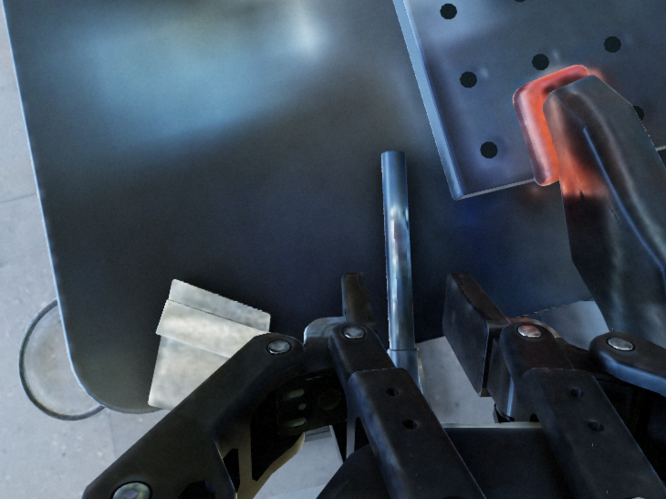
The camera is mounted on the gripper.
**Measure the gap from the fingertips to the spot at pixel (397, 6).**
approx. 10.7 cm

**Along the gripper's axis, how far is the spot at pixel (575, 337) ahead of the jaws?**
approx. 2.0 cm

**Which direction and how far sideways to align the fingertips with the spot at pixel (550, 283)?**
right: 5.5 cm

**Tell me whether the hand should shift up or down, as the wrist camera sees it, to point at the spot at pixel (575, 337).**
down

**How far must I translate sideways so my jaws align with the spot at pixel (575, 337)?**
right: 7.1 cm

